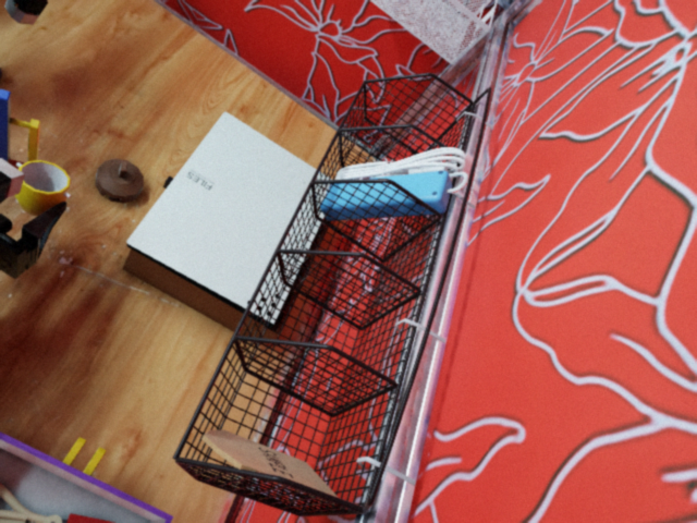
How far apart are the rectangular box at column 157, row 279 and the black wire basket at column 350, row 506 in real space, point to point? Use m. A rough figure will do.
Around 0.49 m.
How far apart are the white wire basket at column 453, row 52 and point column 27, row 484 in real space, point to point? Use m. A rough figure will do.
Around 0.83 m.
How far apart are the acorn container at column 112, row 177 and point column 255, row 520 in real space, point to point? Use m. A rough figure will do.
Around 0.54 m.
